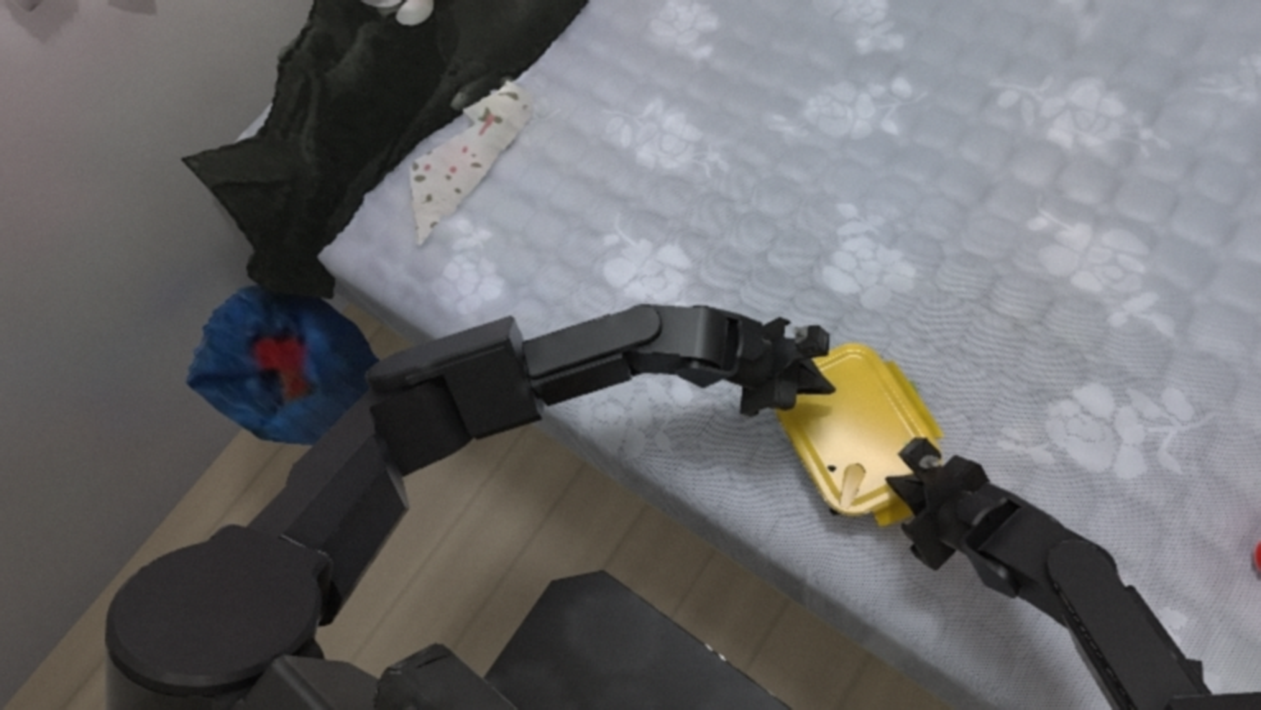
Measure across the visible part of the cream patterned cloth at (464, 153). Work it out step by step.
Actual size: about 27.8 cm
Opposite edges: (412, 210), (525, 89)
Apparent size = sqrt((525 - 412)^2 + (210 - 89)^2) = 166 px
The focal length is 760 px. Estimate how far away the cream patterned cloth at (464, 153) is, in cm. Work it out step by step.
Distance from the camera = focal length * actual size / apparent size = 760 * 27.8 / 166 = 127.3 cm
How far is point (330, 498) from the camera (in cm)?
60.6
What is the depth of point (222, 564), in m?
0.506
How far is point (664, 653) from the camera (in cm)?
114.4
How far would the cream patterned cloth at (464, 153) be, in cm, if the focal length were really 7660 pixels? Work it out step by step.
Distance from the camera = focal length * actual size / apparent size = 7660 * 27.8 / 166 = 1282.8 cm
